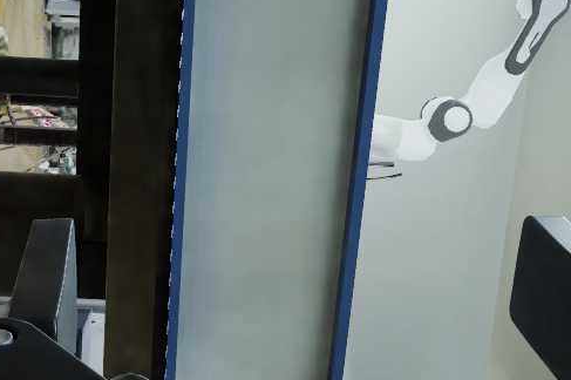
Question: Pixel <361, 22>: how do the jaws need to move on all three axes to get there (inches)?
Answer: 0.8 right, 1.4 up, 1.2 forward

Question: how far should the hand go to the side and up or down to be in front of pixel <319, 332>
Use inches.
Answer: 0.6 right, 1.6 down

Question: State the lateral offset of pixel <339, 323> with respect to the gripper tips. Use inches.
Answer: 0.7 right

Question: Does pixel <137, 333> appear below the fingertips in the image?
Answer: yes

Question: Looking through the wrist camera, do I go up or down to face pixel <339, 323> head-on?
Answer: down

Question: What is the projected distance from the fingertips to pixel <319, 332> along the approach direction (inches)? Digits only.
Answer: 1.2

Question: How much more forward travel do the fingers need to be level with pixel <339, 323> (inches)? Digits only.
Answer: 0.9

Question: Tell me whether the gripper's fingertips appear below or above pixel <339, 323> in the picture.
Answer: above

